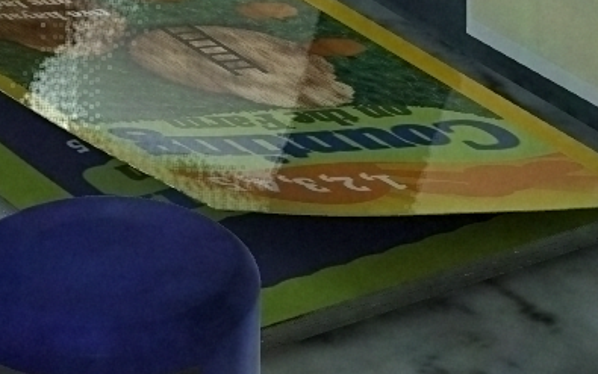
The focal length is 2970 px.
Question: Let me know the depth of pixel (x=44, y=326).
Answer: Maybe 14.3 inches.

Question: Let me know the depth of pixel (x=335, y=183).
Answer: Maybe 25.5 inches.

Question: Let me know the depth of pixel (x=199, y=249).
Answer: Maybe 15.0 inches.

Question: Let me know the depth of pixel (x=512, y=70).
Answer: Maybe 29.5 inches.

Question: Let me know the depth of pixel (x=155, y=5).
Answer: Maybe 29.7 inches.

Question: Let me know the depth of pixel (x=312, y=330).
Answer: Maybe 24.9 inches.

